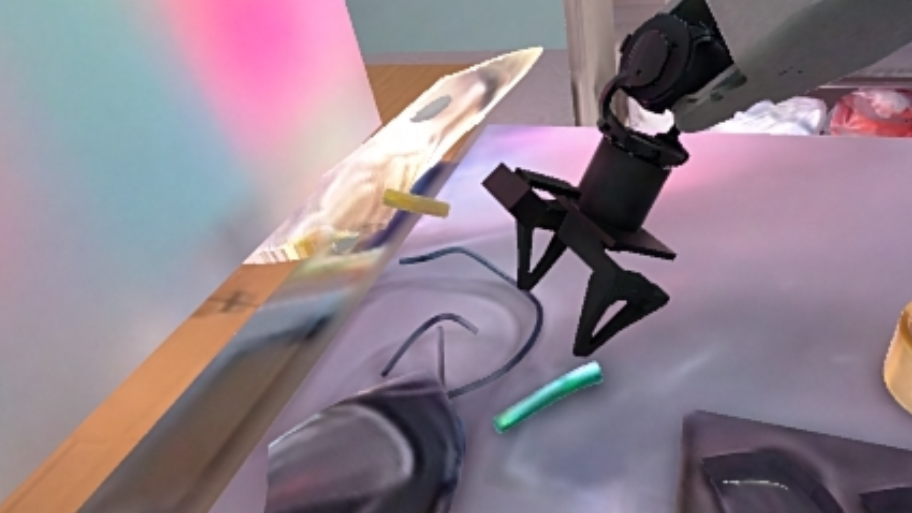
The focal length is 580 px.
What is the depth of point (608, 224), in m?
0.420
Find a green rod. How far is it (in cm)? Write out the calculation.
Position in the image: (526, 406)
Endpoints: (493, 424), (600, 369)
Span in the image = √((600 - 493)² + (424 - 369)²) = 120 px
Actual span ≈ 10.5 cm
Distance from the camera = focal length × actual span / span in the image = 580 × 10.5 / 120 = 50.8 cm
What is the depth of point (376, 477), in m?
0.433
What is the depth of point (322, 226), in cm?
74.7
